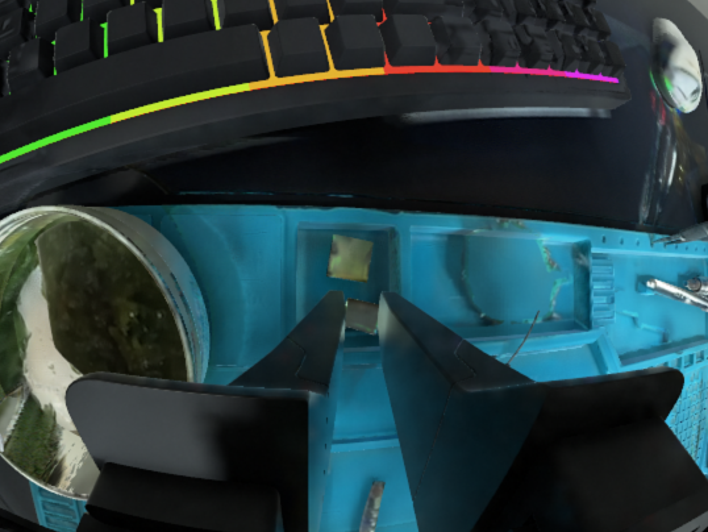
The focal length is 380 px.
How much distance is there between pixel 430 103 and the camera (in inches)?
5.09

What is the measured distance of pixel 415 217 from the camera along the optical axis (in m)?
0.131

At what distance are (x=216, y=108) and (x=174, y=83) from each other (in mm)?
15

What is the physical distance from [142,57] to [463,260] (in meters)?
0.131

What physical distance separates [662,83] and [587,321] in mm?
203

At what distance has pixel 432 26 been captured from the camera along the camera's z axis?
0.384 ft

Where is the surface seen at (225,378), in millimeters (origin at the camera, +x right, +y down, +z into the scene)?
(-43, 38, 121)

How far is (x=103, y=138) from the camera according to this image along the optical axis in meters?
0.095

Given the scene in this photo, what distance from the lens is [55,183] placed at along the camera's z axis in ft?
0.330

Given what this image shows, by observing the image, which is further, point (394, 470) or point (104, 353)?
point (394, 470)

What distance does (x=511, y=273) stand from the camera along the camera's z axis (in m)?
0.149

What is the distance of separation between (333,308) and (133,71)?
88mm

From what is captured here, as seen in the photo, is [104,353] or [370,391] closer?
[104,353]

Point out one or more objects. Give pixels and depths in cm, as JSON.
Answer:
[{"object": "white computer mouse", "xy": [678, 83], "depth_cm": 18.3}, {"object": "small gold square component", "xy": [358, 257], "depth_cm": 13.2}, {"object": "metal spudger", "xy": [375, 499], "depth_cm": 12.4}]

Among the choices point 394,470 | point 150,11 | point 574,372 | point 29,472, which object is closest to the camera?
point 29,472

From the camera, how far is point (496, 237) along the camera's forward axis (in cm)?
14.9

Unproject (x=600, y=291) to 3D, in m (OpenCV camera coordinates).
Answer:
(0.117, 0.012, 0.156)

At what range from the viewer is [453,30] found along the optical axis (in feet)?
0.372
